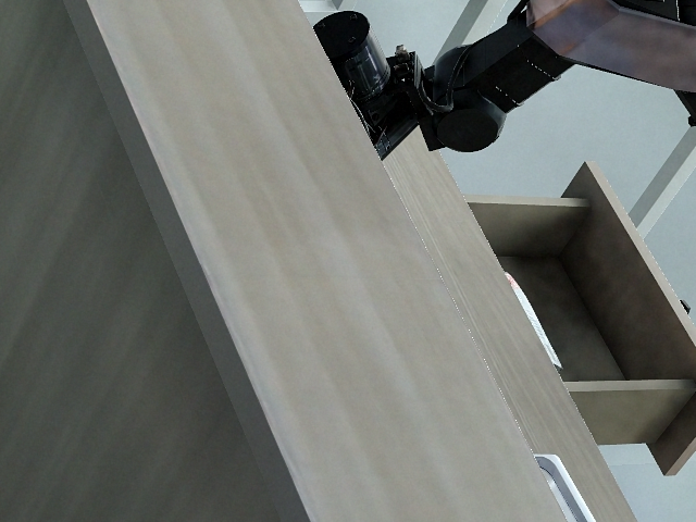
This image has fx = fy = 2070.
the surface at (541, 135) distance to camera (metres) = 3.53
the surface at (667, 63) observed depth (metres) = 1.63
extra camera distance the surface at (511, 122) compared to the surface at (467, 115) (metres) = 1.83
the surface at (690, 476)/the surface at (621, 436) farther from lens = surface at (690, 476)
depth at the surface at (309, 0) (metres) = 3.47
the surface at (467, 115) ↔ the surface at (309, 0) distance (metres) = 1.82
